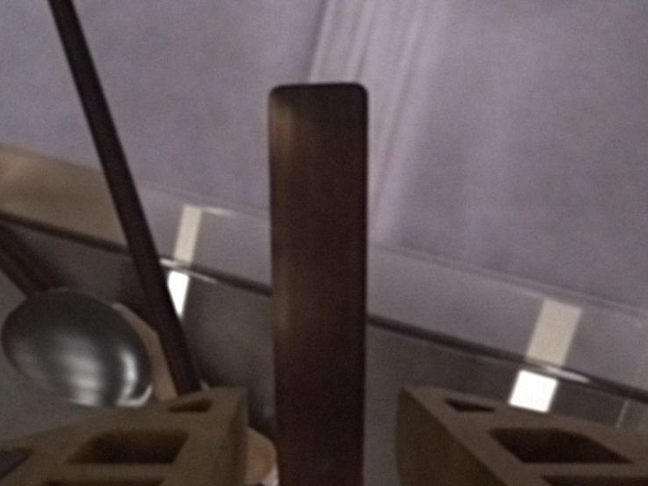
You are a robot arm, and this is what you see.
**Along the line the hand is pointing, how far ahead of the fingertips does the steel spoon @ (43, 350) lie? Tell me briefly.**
About 0.069 metres.

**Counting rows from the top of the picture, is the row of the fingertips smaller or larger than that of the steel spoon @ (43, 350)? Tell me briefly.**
The row number is larger for the fingertips.

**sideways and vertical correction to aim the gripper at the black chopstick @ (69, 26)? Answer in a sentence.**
Go 0.044 metres left and 0.062 metres up.

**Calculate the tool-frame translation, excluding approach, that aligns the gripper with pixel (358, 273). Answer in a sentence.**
Move 0.006 metres right and 0.024 metres up to align with pixel (358, 273).

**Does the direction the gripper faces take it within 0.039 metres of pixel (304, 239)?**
Yes.

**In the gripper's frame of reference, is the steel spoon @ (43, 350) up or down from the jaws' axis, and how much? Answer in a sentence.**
The TCP, moving up or down in the gripper's own frame to center on the steel spoon @ (43, 350), needs to go 0.031 metres down.

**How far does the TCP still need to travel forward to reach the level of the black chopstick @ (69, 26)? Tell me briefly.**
Something like 0.026 metres.

